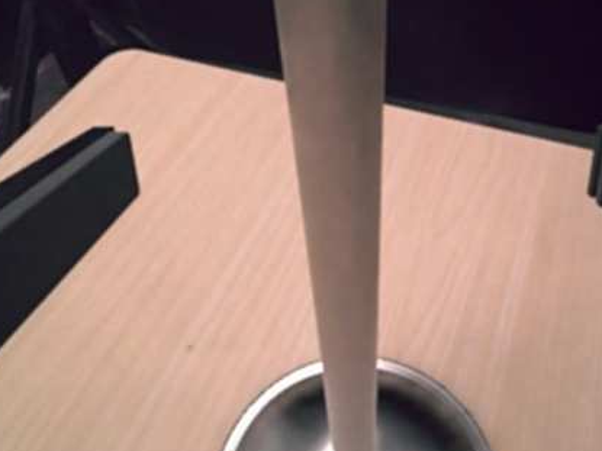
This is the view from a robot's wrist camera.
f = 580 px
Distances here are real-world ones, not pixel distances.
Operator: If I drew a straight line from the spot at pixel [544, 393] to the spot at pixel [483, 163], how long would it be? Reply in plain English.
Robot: Roughly 0.188 m.
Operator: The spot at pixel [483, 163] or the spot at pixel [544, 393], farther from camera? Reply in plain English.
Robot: The spot at pixel [483, 163] is more distant.
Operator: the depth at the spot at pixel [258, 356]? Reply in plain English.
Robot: 0.356 m or so.
